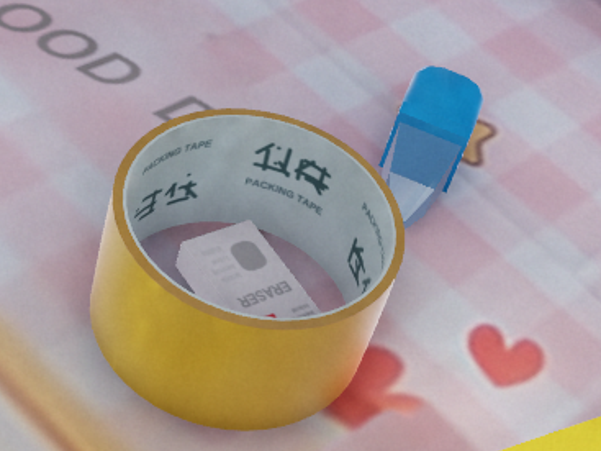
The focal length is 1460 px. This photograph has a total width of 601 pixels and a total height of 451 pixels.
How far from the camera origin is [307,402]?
41.4cm

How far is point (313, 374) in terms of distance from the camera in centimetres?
40.3

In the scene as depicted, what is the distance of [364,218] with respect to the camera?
436 mm

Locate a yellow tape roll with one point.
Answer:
(156,328)

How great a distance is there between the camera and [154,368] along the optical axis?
403 mm

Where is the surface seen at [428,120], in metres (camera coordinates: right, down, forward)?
(0.042, -0.035, 0.482)

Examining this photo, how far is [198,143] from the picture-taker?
1.428ft

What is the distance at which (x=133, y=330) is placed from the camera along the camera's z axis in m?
0.40

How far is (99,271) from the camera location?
41.6 cm

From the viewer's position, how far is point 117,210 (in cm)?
39.7
